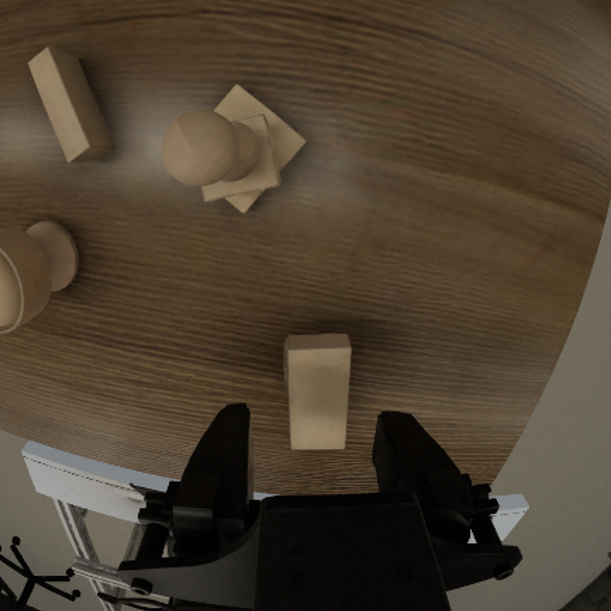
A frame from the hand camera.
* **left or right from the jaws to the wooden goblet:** left
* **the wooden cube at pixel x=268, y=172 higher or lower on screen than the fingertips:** higher
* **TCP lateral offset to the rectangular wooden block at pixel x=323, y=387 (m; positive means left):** -0.006
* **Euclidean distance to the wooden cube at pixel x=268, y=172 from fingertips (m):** 0.098
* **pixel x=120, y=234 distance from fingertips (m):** 0.141
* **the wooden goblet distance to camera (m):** 0.150
